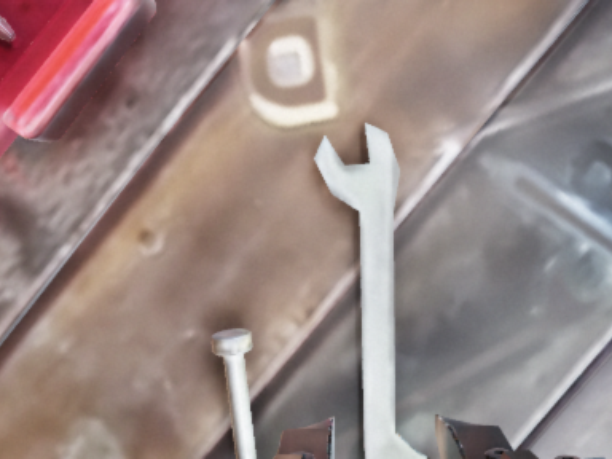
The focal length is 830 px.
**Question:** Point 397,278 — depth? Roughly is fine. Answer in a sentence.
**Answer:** Its depth is about 27 cm.

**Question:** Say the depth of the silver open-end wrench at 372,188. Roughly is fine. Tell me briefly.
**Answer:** 27 cm or so.

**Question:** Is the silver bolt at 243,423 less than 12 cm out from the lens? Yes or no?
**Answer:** no

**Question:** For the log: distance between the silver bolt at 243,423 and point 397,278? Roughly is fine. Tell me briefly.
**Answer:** approx 7 cm

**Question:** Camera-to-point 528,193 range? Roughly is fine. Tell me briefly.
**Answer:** Around 27 cm.

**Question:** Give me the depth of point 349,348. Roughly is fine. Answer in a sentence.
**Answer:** It's about 27 cm away.

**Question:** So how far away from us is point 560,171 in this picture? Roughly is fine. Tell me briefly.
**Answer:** Roughly 27 cm.

